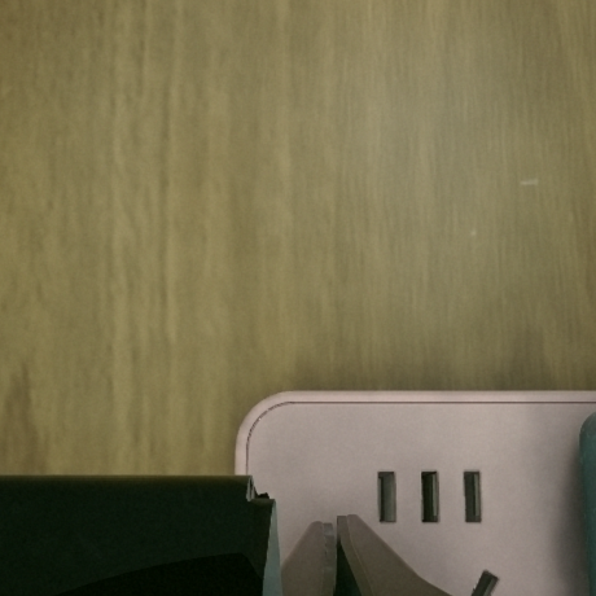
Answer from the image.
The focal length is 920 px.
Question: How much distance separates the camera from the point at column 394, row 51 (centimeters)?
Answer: 18.0

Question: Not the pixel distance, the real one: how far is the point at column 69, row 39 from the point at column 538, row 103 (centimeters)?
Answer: 9.2

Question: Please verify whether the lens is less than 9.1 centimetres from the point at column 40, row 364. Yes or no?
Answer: no

